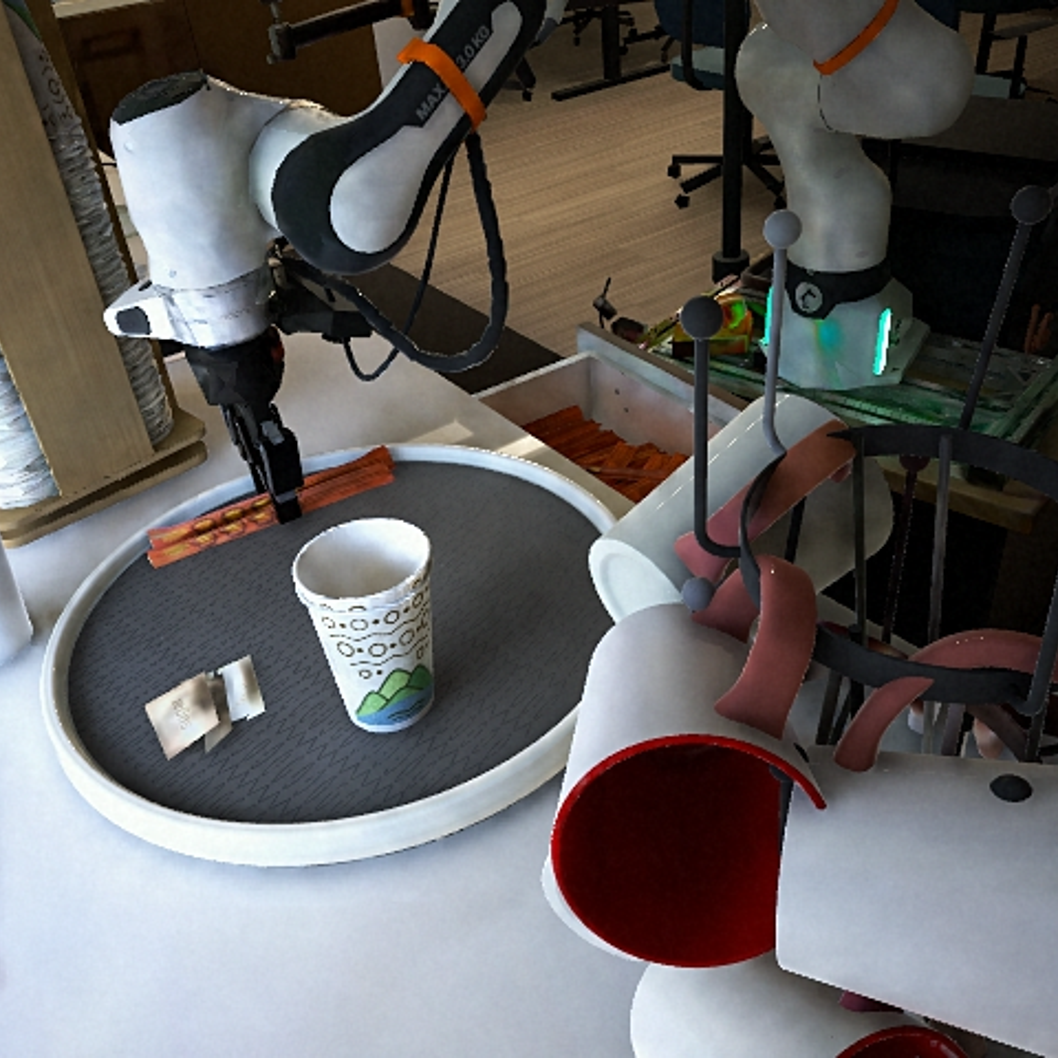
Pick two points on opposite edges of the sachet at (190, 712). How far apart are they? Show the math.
Physical size: about 4.1 cm
Opposite edges: (156, 732), (211, 701)
Size in pixels = sqrt((211 - 156)^2 + (732 - 701)^2) = 63 px
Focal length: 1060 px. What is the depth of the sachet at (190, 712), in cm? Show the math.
Distance from the camera = focal length * physical size / size in pixels = 1060 * 4.1 / 63 = 69.0 cm
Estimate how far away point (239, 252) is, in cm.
77.1
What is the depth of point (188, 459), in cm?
105.0
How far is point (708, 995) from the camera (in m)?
0.39
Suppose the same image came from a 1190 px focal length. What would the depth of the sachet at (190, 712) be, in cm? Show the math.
Distance from the camera = focal length * physical size / size in pixels = 1190 * 4.1 / 63 = 77.4 cm
